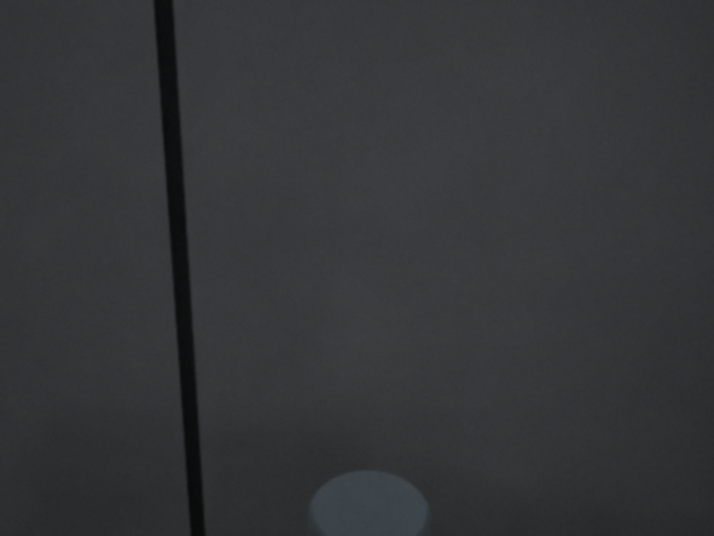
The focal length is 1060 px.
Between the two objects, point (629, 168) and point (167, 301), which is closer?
point (629, 168)

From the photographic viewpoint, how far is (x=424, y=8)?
0.259 m

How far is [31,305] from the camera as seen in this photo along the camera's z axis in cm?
30.1

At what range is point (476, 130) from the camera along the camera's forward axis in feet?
0.900

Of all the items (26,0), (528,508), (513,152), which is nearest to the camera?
(26,0)

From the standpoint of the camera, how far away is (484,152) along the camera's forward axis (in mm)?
277

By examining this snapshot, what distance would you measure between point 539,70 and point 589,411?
0.109 m

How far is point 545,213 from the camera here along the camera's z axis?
0.939 ft

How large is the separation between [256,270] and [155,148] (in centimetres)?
4.5

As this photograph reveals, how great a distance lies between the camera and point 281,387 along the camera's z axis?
0.315 m

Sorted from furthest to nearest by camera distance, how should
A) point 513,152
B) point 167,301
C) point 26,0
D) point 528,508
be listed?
point 528,508
point 167,301
point 513,152
point 26,0

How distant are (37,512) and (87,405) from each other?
0.159 ft

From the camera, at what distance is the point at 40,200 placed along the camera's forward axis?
28.4 cm

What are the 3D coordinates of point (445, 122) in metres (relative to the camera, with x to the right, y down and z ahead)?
(0.023, -0.037, 0.273)

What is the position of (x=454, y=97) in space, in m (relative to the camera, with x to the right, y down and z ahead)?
(0.025, -0.043, 0.270)

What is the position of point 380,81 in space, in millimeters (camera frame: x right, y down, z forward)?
(6, -47, 268)

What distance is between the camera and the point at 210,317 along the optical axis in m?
0.303

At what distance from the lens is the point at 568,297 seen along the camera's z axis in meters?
0.299

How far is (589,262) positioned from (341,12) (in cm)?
9.8

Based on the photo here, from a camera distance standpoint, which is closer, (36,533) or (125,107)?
(125,107)

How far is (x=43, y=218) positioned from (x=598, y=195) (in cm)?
15.0

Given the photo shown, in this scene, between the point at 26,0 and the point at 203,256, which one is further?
the point at 203,256

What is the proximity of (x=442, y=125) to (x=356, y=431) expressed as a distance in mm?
102
